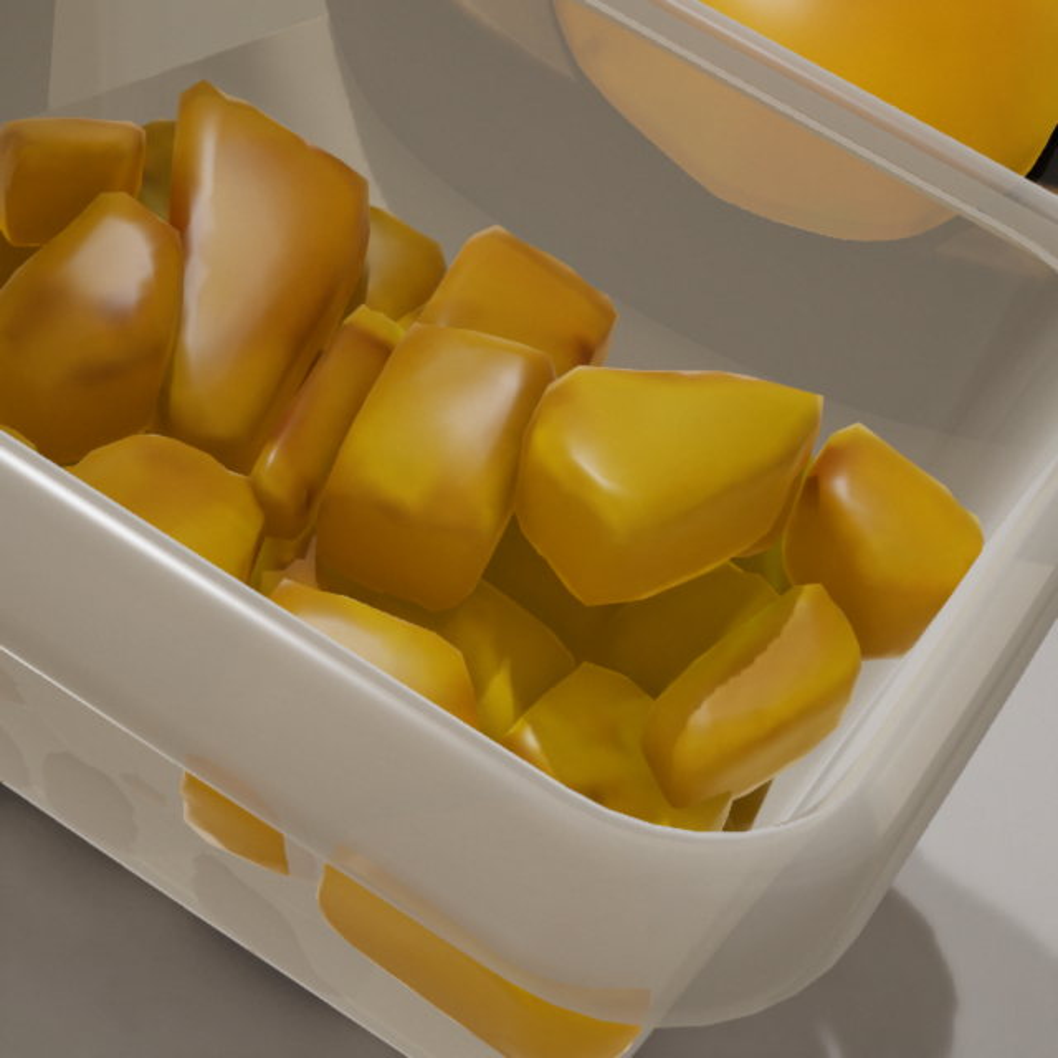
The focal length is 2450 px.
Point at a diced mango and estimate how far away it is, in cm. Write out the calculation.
Location: (716, 460)
Edges: (515, 483), (790, 493)
Span in pixels = sqrt((790 - 515)^2 + (493 - 483)^2) = 275 px
Physical span: about 3.5 cm
Distance from the camera = focal length * physical span / span in pixels = 2450 * 3.5 / 275 = 31.2 cm
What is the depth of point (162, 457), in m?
0.305
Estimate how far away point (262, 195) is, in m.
0.335
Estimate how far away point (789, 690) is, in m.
0.300
